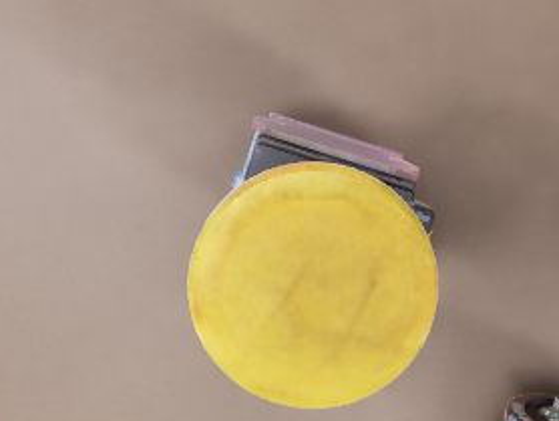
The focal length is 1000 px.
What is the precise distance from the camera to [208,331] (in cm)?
15.5

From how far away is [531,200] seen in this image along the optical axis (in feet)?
0.744

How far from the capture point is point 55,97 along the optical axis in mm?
227

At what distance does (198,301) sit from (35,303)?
0.095 m

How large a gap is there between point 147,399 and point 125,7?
0.092 m

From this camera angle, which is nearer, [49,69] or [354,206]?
[354,206]

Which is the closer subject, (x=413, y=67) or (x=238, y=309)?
(x=238, y=309)

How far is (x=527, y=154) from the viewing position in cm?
22.4

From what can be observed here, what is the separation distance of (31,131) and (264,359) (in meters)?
0.101

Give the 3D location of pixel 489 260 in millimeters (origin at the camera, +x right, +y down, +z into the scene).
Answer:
(49, 12, 230)

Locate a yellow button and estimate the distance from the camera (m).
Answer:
(304, 254), 0.150 m

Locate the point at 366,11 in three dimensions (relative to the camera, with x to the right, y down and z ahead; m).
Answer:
(0.019, -0.044, 0.219)

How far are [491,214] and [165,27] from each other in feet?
0.280

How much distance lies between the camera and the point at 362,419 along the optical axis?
0.240 m

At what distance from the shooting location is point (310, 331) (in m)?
0.152

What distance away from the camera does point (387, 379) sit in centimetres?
15.6

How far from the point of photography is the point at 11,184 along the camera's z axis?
0.232m
